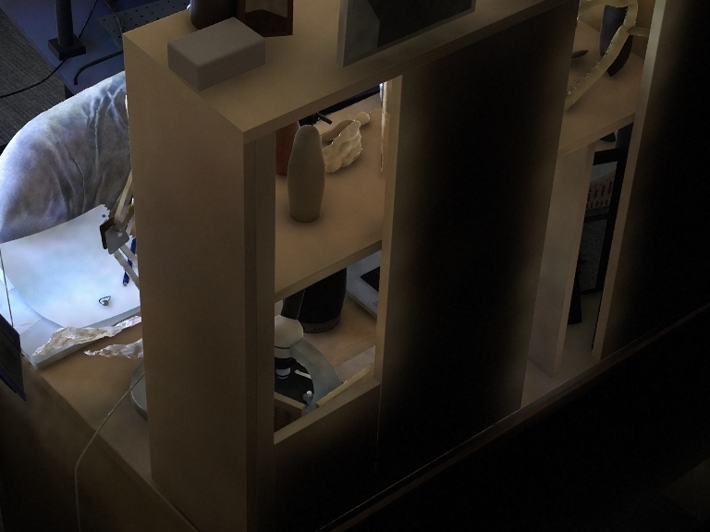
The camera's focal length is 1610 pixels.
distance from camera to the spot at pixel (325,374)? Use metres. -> 2.23 m
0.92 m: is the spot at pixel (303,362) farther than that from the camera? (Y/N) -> Y
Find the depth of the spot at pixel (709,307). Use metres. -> 2.71 m
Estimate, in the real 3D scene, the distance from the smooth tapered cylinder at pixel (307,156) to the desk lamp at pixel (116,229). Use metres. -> 0.36 m
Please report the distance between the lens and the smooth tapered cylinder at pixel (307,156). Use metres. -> 1.99 m
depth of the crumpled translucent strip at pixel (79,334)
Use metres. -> 2.50 m
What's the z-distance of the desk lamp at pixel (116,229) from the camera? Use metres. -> 2.21 m
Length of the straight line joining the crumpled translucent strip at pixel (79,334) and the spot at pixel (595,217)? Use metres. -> 0.84 m
